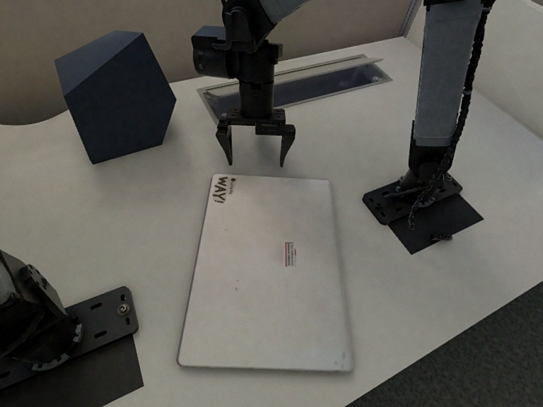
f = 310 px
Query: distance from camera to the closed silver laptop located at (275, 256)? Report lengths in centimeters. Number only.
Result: 48.0
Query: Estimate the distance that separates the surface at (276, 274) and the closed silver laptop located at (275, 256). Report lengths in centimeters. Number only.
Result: 3.0
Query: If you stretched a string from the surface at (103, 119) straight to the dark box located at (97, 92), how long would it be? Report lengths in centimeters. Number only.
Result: 5.1
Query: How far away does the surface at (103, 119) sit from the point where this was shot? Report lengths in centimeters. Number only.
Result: 52.2
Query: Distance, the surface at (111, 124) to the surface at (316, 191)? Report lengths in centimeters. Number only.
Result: 38.2
